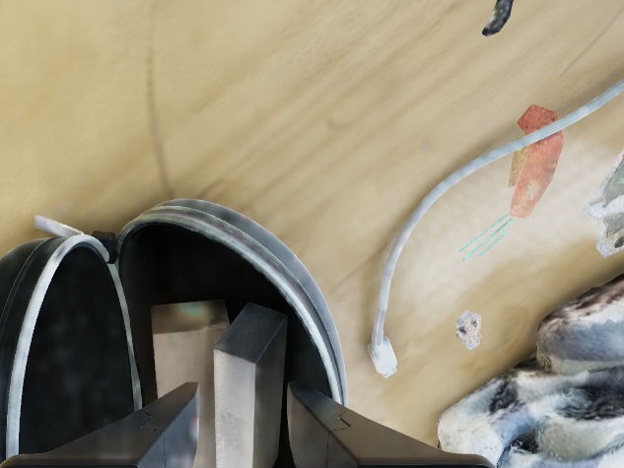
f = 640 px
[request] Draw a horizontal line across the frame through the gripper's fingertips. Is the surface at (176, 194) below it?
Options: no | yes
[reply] no
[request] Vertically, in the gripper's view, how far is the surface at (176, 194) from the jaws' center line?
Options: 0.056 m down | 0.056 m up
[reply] 0.056 m up
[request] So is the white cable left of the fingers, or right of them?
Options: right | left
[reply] right
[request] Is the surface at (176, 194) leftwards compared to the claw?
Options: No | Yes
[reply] Yes
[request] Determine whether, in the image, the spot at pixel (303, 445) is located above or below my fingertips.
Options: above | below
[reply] below
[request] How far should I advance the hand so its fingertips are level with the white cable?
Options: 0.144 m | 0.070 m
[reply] 0.070 m
